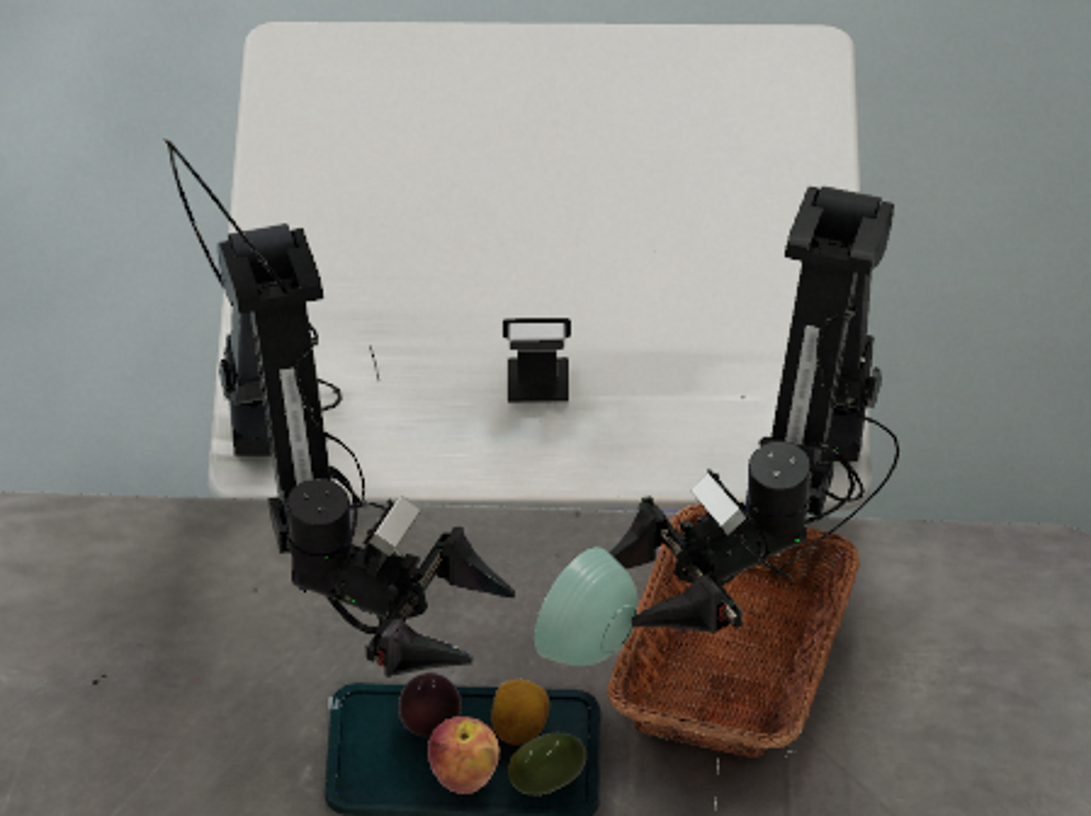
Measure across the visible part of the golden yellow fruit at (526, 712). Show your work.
Physical span ≈ 5.8 cm
Edge pixels: (491, 712), (549, 712)
Apparent span = 549 − 491 = 58 px
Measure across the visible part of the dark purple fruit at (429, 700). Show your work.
Physical span ≈ 6.3 cm
Edge pixels: (403, 721), (454, 682)
Apparent span = √((454 − 403)² + (721 − 682)²) = 64 px
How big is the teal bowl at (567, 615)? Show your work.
Physical span ≈ 11.6 cm
Edge pixels: (543, 657), (627, 573)
Apparent span = √((627 − 543)² + (657 − 573)²) = 119 px
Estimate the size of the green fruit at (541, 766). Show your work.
Physical span ≈ 8.2 cm
Edge pixels: (512, 786), (580, 741)
Apparent span = √((580 − 512)² + (786 − 741)²) = 82 px
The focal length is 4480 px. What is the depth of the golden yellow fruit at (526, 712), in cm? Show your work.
Depth = focal length × physical span ÷ apparent span = 4480 × 5.8 ÷ 58 = 448.0 cm
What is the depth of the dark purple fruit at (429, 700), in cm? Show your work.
Depth = focal length × physical span ÷ apparent span = 4480 × 6.3 ÷ 64 = 441.0 cm
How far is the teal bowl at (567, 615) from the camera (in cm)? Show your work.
Depth = focal length × physical span ÷ apparent span = 4480 × 11.6 ÷ 119 = 436.7 cm
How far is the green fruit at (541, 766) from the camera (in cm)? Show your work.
Depth = focal length × physical span ÷ apparent span = 4480 × 8.2 ÷ 82 = 448.0 cm
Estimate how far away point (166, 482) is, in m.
5.736
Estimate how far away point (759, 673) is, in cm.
452.7
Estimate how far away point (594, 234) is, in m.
4.935
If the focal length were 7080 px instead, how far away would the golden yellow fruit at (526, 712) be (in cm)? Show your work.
Depth = focal length × physical span ÷ apparent span = 7080 × 5.8 ÷ 58 = 708.0 cm
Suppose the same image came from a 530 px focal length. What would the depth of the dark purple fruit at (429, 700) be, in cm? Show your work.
Depth = focal length × physical span ÷ apparent span = 530 × 6.3 ÷ 64 = 52.2 cm
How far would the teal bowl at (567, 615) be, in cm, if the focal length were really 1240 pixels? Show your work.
Depth = focal length × physical span ÷ apparent span = 1240 × 11.6 ÷ 119 = 120.9 cm
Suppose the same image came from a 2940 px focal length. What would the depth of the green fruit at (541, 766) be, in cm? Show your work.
Depth = focal length × physical span ÷ apparent span = 2940 × 8.2 ÷ 82 = 294.0 cm
